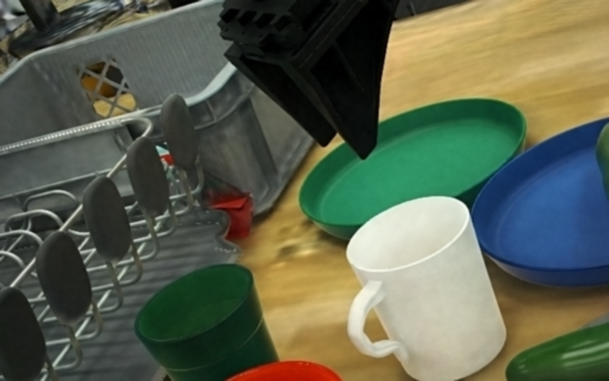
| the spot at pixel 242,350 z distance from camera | 23.8 inches |
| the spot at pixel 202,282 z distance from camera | 25.8 inches |
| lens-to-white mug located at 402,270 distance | 22.1 inches |
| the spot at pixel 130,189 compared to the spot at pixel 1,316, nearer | The spot at pixel 1,316 |
